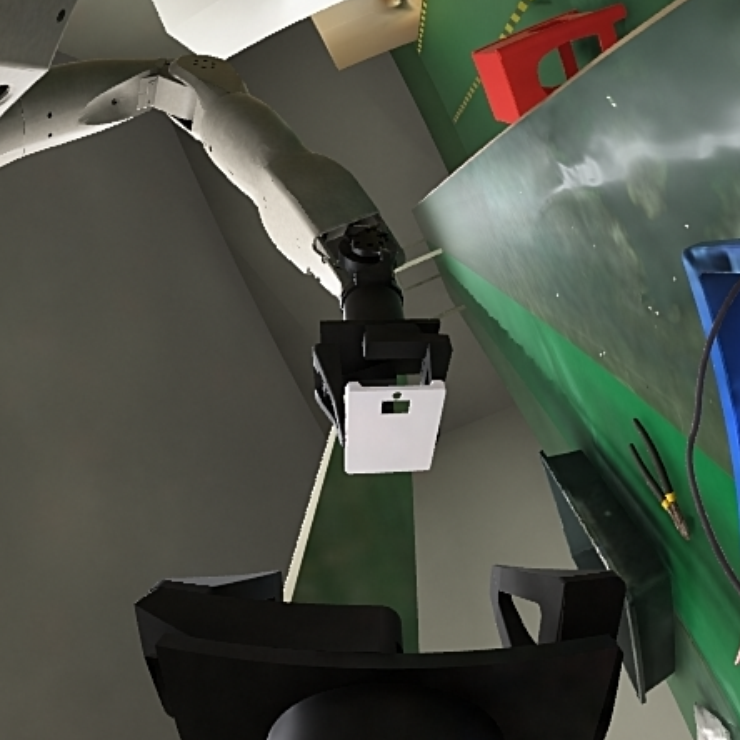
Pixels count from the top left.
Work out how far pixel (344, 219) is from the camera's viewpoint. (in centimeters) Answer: 47.8
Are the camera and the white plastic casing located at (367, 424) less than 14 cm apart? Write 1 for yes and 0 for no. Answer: 0
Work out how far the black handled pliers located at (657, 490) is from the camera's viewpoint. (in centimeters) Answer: 48.2
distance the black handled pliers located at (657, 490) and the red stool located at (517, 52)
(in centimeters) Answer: 123.4
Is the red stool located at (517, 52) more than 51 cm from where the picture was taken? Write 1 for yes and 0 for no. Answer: 1
